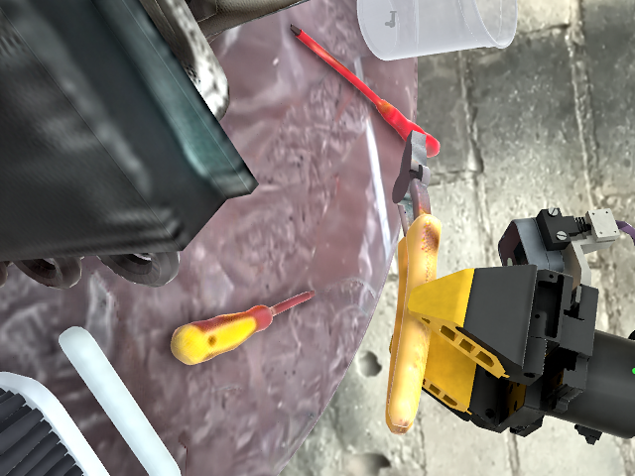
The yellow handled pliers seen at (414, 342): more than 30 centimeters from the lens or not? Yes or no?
yes
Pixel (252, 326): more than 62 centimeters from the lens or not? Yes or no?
no
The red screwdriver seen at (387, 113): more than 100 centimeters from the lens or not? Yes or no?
no
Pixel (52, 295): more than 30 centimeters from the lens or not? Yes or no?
yes
